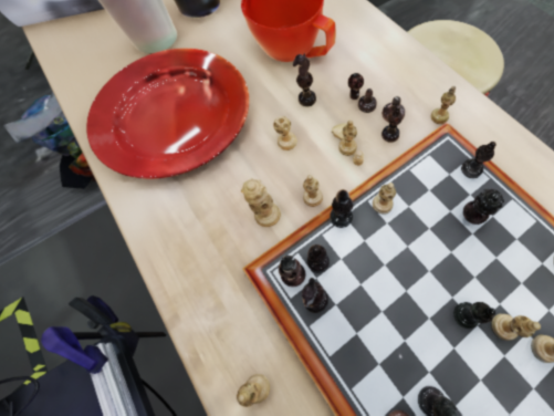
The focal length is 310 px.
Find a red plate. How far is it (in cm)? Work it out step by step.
Location: (186, 116)
Endpoints: (88, 140), (247, 87)
Apparent size = √((247 - 88)² + (140 - 87)²) = 168 px
Physical size ≈ 25.7 cm
Depth = focal length · physical size / apparent size = 310 · 25.7 / 168 = 47.4 cm
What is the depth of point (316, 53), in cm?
55.2
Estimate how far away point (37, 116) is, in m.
1.41
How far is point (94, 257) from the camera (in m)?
1.44
